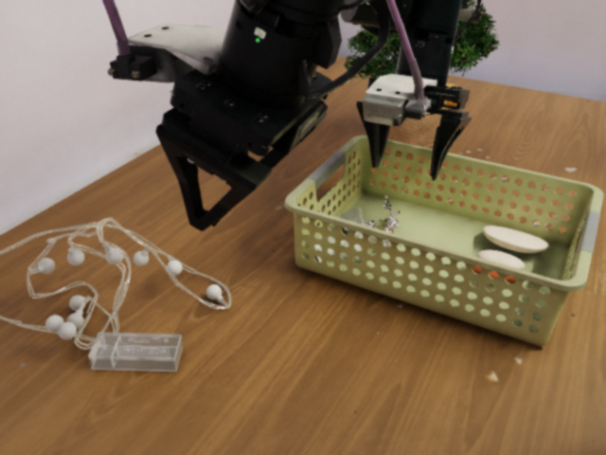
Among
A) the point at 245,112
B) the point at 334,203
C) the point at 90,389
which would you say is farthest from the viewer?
the point at 334,203

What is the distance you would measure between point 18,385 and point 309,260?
30.2cm

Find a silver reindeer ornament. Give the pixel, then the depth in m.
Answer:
[391,223], 0.705 m

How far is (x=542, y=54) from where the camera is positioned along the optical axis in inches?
47.40

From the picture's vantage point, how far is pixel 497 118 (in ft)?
3.421

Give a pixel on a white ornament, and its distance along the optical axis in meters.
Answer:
[506,242], 0.663 meters

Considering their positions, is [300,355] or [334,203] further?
[334,203]

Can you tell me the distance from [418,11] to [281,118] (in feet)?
1.153

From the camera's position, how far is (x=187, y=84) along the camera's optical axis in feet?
1.090

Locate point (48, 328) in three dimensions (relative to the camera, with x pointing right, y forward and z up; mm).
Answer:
(-228, 533, -91)

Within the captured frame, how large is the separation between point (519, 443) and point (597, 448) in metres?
0.060

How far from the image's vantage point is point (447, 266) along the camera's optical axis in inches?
22.09

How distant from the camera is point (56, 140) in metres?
0.791

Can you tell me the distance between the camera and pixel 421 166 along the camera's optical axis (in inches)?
29.33

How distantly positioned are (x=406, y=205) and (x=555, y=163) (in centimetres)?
28.3

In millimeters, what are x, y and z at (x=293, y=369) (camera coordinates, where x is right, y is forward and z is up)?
(-9, 535, -128)

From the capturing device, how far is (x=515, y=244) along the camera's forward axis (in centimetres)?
65.9

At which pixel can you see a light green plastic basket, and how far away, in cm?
[434, 223], 74.1 cm

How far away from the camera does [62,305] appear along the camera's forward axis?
0.602 meters

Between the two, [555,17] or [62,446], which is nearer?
[62,446]

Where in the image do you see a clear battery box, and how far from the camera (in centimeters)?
(117,351), 52.5 centimeters
